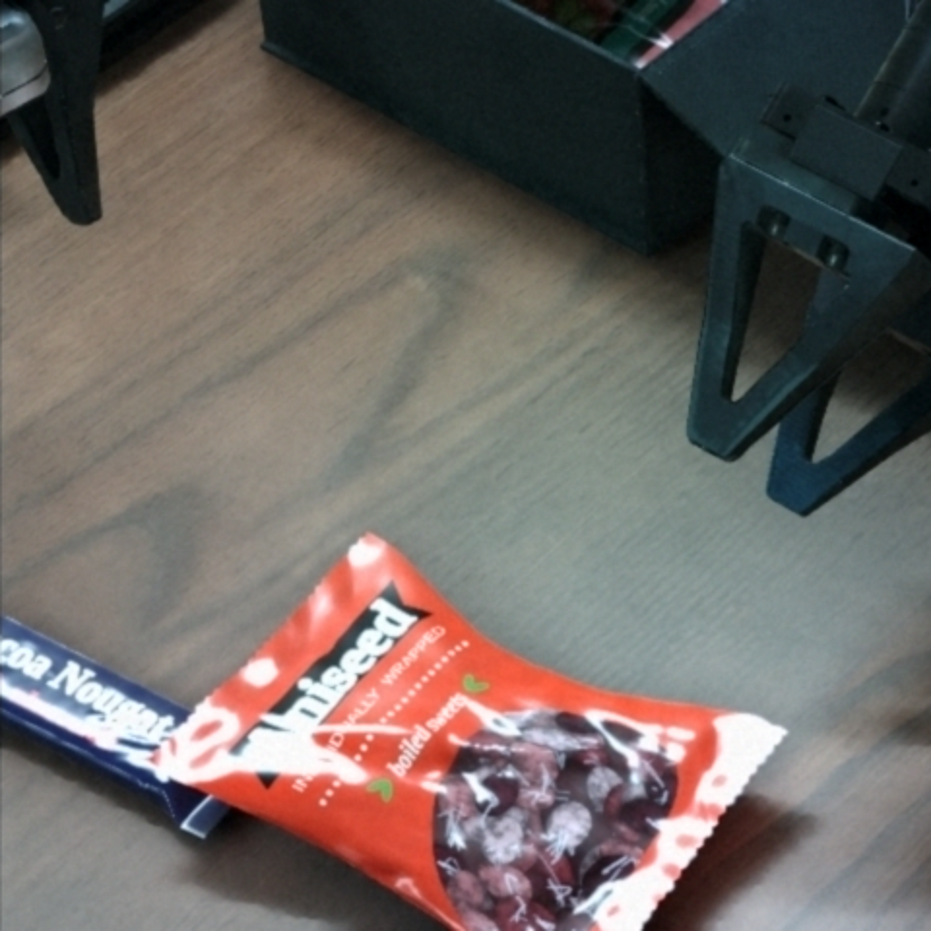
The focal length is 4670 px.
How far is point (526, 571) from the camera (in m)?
1.431
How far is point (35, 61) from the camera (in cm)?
117.1
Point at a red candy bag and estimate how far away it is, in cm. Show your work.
Pixel: (547, 792)
Edges: (255, 657), (686, 862)
Span in pixels = sqrt((686 - 255)^2 + (862 - 657)^2) = 477 px
Physical span ≈ 14.6 cm
Depth = focal length * physical span / span in pixels = 4670 * 14.6 / 477 = 142.9 cm
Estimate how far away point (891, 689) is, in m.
1.387
